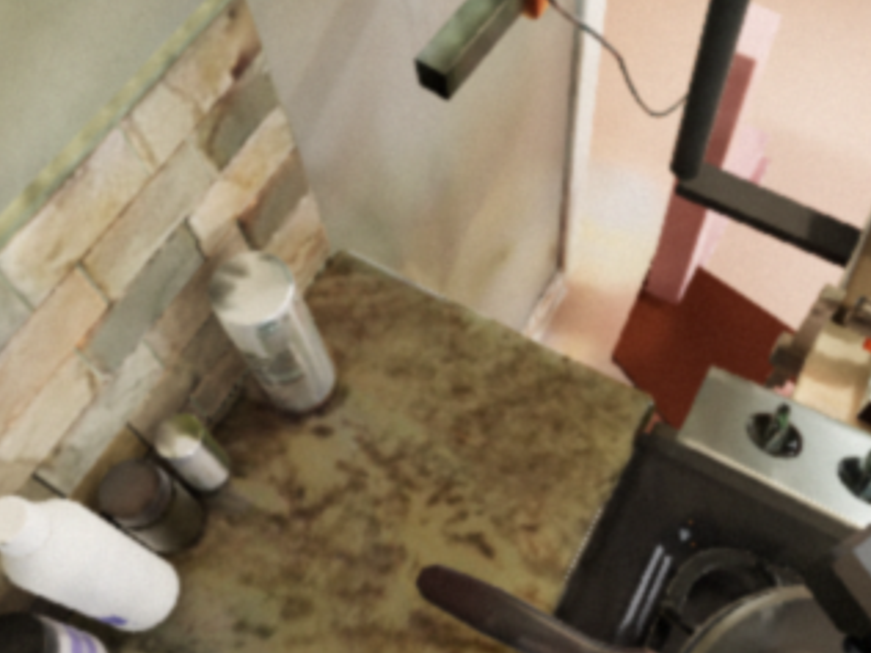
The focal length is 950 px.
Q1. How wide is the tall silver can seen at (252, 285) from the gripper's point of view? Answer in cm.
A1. 5.1

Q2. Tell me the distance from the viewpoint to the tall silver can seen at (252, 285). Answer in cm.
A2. 60.9

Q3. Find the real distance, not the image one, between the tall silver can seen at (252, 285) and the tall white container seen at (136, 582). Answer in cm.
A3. 19.5

